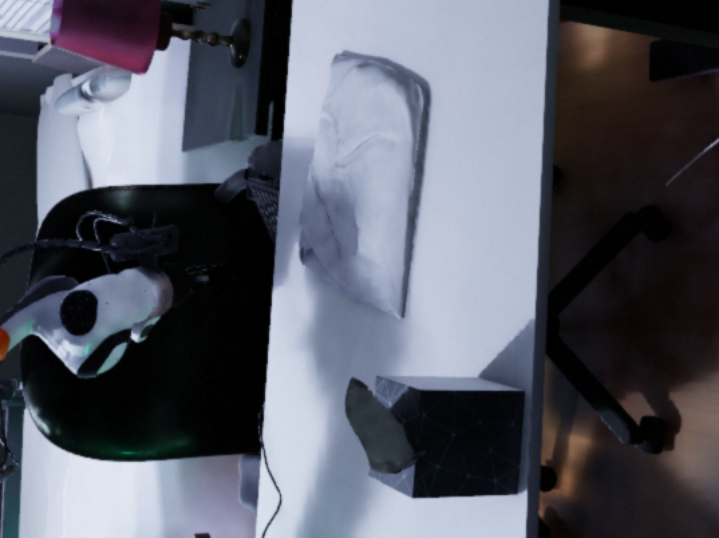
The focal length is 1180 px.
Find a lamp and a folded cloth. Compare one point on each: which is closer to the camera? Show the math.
Lamp: at (105, 35), depth ≈ 224.8 cm
Folded cloth: at (383, 173), depth ≈ 155.2 cm
Comparison: 155.2 < 224.8
Answer: folded cloth
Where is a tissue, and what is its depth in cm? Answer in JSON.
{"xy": [382, 439], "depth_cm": 114.8}
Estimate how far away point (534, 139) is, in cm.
127.6
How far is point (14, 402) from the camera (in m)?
2.284
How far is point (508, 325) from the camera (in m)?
1.285
